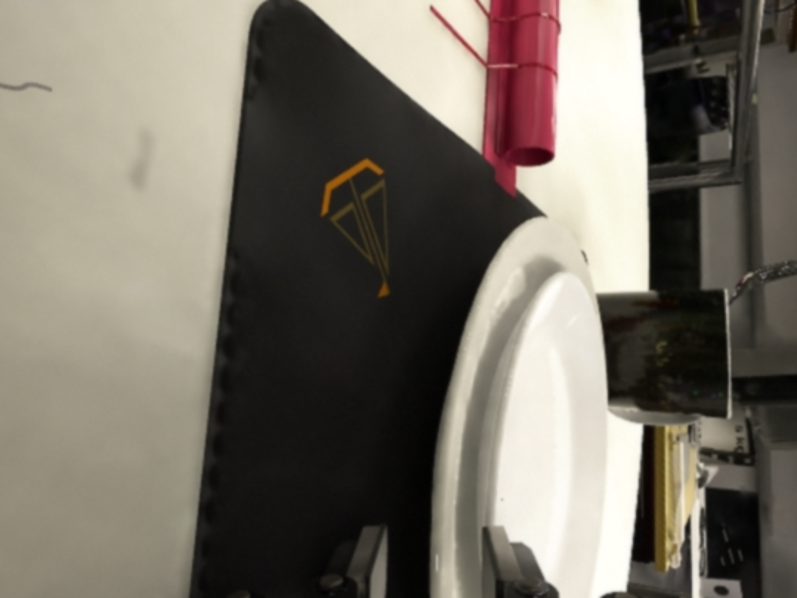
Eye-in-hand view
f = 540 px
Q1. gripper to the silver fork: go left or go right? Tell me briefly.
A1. Confirmed: right.

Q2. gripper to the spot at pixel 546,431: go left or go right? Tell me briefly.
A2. Confirmed: right.

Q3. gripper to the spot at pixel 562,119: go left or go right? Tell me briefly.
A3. Confirmed: right.

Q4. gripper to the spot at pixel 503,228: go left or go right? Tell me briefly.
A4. Confirmed: right.

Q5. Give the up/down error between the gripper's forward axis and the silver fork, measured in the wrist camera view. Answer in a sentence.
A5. You need 103 mm up.

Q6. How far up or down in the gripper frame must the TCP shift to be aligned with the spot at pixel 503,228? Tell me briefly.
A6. 120 mm up in the wrist view.

